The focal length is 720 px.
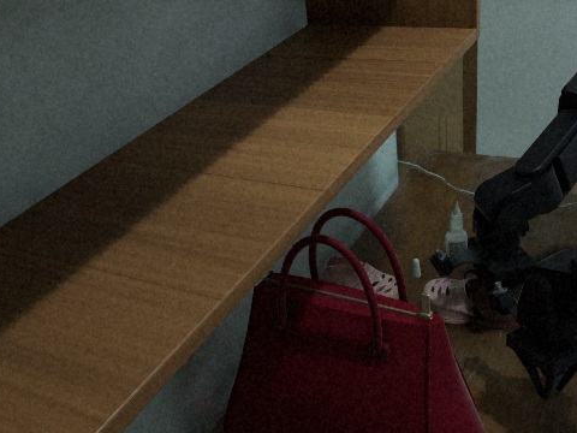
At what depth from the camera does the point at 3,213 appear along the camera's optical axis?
68.2 centimetres

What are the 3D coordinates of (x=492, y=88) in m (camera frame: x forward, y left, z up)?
(2.081, -0.584, 0.367)

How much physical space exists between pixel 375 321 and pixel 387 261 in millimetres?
567

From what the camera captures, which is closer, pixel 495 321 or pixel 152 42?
pixel 152 42

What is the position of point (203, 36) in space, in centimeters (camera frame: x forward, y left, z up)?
(91.9, 10.8, 23.0)

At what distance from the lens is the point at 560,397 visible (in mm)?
995

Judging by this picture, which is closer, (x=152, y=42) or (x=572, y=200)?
(x=152, y=42)

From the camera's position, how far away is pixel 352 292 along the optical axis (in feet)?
2.746

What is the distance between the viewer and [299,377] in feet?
2.753

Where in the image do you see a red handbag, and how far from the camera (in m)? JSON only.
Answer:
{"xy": [372, 356], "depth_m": 0.793}

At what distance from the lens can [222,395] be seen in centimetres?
109.6

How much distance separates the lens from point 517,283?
109.4 centimetres

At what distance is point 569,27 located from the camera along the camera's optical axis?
190.0 cm

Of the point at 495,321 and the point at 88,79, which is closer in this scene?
the point at 88,79

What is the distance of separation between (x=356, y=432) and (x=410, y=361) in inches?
4.38

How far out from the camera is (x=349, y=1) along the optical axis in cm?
110.0

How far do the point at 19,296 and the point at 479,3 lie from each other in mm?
751

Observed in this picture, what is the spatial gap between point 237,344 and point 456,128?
1.294m
